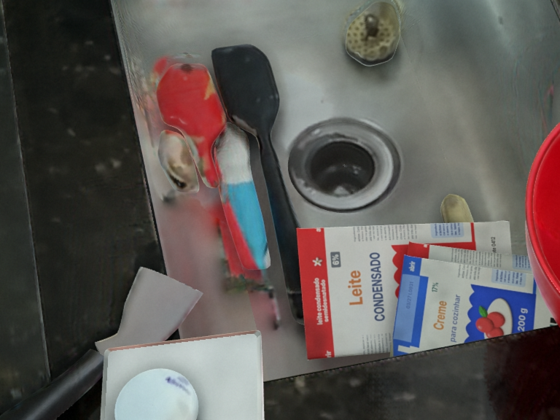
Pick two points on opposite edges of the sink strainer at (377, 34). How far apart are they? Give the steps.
Actual span: about 4.6 cm
Opposite edges: (350, 25), (398, 41)
Span in pixels = sqrt((398 - 350)^2 + (41 - 25)^2) = 51 px
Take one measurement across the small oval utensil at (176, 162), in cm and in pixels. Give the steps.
Actual span: about 2.5 cm
Opposite edges: (161, 168), (191, 157)
Span in pixels = sqrt((191 - 161)^2 + (168 - 157)^2) = 32 px
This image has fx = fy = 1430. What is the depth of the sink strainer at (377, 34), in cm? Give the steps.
Depth = focal length * actual span / span in pixels = 1430 * 4.6 / 51 = 129.0 cm
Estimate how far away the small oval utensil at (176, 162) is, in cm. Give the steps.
Depth = focal length * actual span / span in pixels = 1430 * 2.5 / 32 = 111.7 cm
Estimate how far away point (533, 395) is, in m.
0.862
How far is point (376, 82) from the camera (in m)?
1.245
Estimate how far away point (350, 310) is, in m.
1.061
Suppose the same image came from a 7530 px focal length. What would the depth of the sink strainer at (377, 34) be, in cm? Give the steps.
Depth = focal length * actual span / span in pixels = 7530 * 4.6 / 51 = 679.2 cm
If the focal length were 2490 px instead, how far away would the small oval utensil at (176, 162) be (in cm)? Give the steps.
Depth = focal length * actual span / span in pixels = 2490 * 2.5 / 32 = 194.5 cm
